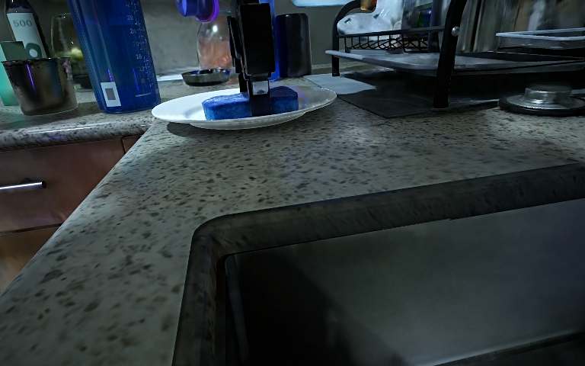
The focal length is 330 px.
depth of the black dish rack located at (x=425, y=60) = 22 inches
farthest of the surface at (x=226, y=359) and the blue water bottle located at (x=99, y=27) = The blue water bottle located at (x=99, y=27)
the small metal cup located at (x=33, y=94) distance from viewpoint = 20 inches
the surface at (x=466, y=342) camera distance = 10 inches
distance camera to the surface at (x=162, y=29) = 38 inches
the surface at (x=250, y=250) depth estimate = 7 inches
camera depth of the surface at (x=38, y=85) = 20 inches
